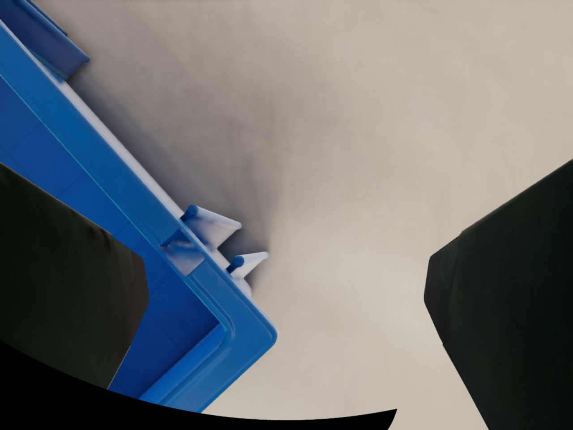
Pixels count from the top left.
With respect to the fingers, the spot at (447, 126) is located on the right.
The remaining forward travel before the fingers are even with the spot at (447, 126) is 0.147 m.
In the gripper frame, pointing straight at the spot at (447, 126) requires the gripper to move down.
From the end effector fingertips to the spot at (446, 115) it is 0.171 m.
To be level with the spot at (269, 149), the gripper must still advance 0.144 m.
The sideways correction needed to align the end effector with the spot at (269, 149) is 0.008 m to the left.
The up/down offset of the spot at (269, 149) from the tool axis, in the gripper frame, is 0.024 m down.
